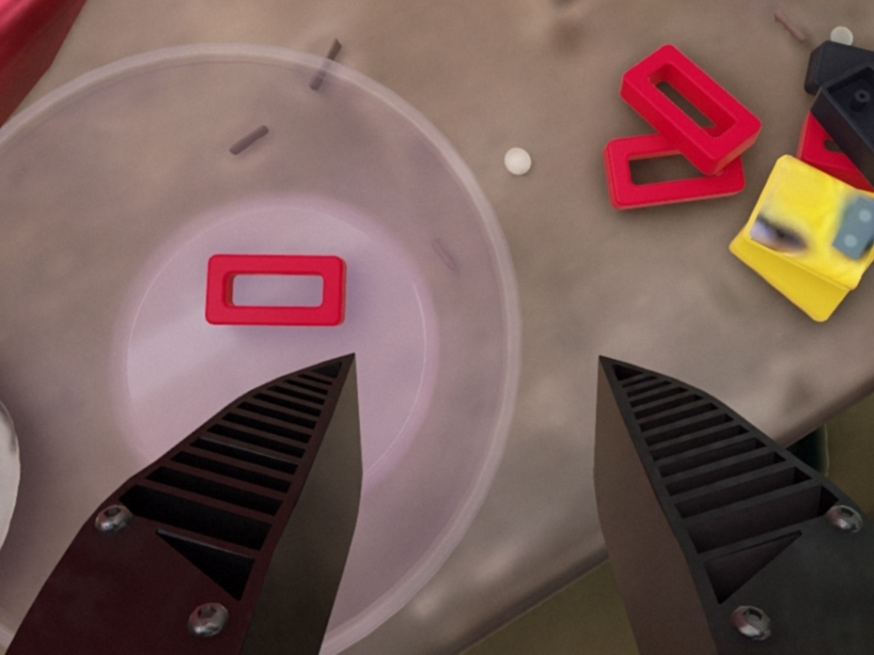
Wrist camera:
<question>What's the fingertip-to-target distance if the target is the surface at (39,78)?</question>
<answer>I estimate 9.6 inches.</answer>
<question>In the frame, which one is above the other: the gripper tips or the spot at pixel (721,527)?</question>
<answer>In the frame, the gripper tips are above the spot at pixel (721,527).</answer>
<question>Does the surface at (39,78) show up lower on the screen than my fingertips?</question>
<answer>No.</answer>
